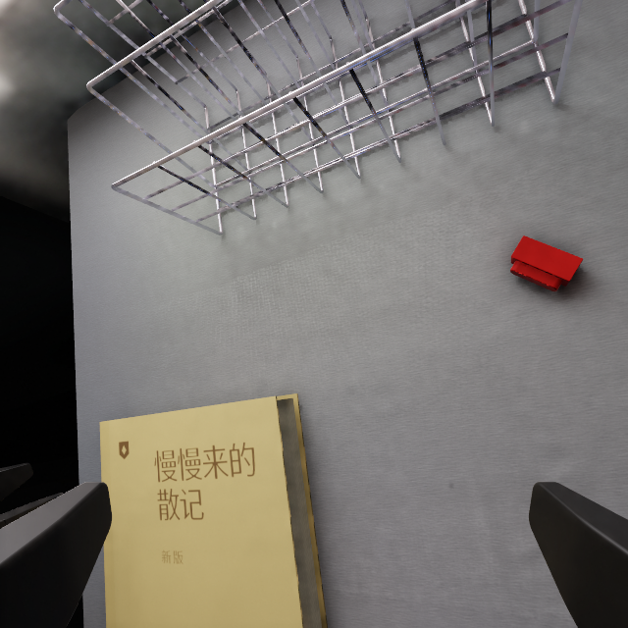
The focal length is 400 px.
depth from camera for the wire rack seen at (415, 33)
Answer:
about 6.4 in
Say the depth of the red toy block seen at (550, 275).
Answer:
about 8.3 in
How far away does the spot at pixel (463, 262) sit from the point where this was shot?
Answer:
about 9.6 in
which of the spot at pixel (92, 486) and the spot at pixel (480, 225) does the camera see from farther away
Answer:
the spot at pixel (480, 225)
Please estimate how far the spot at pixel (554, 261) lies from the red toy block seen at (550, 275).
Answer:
about 0.3 in
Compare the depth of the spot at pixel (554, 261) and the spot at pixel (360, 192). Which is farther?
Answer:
the spot at pixel (360, 192)
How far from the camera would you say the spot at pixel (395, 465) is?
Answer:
about 9.7 in
